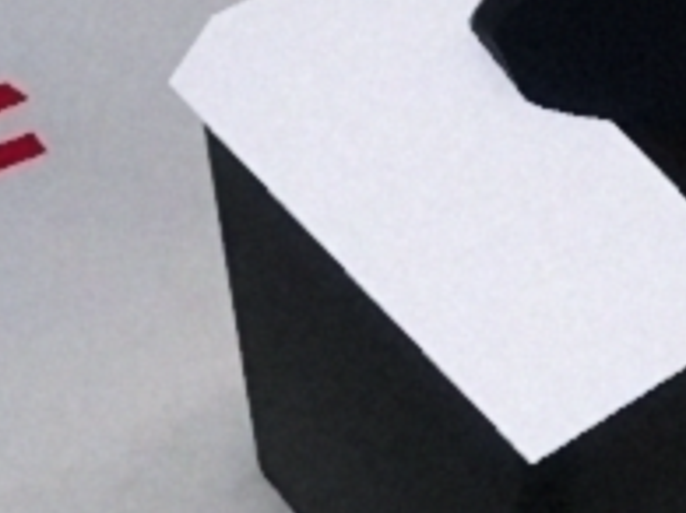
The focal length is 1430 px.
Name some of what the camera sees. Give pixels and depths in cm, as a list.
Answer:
- black box (462, 314): 91.8 cm

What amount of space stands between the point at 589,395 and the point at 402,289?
147 mm

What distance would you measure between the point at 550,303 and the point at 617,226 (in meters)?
0.086

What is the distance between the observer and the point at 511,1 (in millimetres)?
1062

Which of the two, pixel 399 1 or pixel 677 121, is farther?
pixel 399 1

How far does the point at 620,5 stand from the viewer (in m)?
1.013

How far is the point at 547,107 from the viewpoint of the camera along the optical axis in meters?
1.052

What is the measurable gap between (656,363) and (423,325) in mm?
150

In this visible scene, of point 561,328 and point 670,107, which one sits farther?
point 670,107

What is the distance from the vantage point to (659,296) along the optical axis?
917 millimetres

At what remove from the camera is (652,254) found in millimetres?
944

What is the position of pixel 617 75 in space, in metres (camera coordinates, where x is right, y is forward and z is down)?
(0.198, 1.026, -0.131)

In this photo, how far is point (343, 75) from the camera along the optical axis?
3.599ft

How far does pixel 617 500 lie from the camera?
93.0 cm

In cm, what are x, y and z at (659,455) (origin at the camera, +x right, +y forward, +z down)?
(20.9, 92.5, 13.1)

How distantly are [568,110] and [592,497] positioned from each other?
0.298 m

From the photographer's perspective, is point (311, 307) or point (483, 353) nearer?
point (483, 353)

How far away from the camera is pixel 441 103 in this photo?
1.067m
